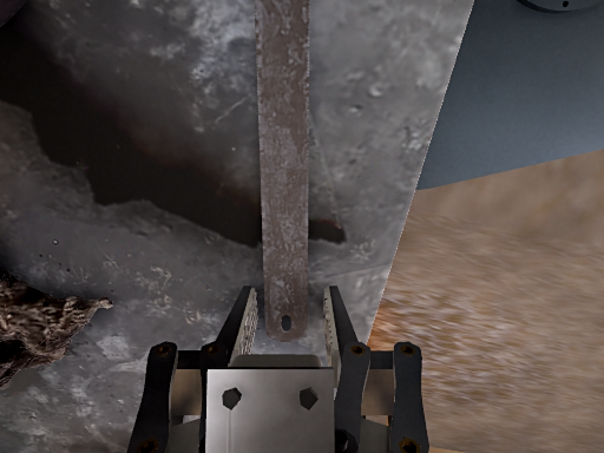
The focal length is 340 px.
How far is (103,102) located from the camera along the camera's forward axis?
16.7 cm

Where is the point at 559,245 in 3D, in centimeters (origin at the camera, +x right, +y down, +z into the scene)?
(57.0, 4.3, 75.8)

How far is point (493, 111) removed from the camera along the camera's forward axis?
0.43 meters

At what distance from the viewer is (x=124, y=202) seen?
7.19 inches

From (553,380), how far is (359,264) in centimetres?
98.7

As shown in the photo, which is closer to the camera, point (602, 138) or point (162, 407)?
point (162, 407)

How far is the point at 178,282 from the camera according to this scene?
0.20m

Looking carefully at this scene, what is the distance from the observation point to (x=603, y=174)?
2.320 ft

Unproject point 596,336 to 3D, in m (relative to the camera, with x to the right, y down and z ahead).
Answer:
(0.715, 0.268, 0.833)

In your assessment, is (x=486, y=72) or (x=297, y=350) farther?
(x=486, y=72)

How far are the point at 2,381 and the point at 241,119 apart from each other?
191mm

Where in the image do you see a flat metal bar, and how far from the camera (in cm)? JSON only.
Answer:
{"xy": [290, 281], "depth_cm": 19.2}

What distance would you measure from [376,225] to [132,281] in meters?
0.14

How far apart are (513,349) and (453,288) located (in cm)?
24.2

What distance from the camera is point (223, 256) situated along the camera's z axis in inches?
7.58

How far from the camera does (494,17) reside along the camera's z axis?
399 mm

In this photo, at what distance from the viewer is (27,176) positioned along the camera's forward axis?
17.9 centimetres

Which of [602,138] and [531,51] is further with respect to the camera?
[602,138]
